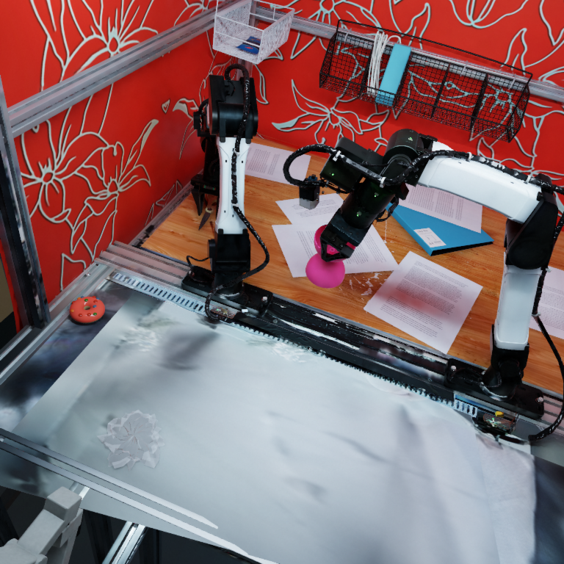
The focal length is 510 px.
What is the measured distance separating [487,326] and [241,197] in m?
0.661

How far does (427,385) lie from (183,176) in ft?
3.002

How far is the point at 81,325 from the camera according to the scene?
104.0 centimetres

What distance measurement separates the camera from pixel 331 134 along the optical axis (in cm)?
169.9

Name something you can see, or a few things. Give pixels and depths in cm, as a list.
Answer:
- red spotted toy (77, 309): 103.6 cm
- black wire basket (485, 84): 137.3 cm
- white wire basket (280, 32): 140.1 cm
- white paper sheet (433, 308): 124.0 cm
- crumpled plastic film (127, 437): 86.2 cm
- blue folder (452, 237): 145.4 cm

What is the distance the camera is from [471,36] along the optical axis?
139.3cm

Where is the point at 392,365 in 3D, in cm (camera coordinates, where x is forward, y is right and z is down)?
(109.4, 23.6, 17.8)

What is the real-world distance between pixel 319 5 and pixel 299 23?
71mm

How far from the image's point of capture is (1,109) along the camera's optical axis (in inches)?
28.86

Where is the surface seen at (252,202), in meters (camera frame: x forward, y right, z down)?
(1.463, -0.083, -0.227)

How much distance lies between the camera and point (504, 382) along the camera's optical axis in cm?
101.4

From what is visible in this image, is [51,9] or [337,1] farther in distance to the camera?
[337,1]

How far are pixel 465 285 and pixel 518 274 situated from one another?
1.559 ft

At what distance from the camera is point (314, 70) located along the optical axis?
5.222ft

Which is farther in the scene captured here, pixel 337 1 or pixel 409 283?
pixel 337 1

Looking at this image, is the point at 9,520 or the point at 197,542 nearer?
the point at 197,542

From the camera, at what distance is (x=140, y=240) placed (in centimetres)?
131.8

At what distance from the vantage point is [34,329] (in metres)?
1.012
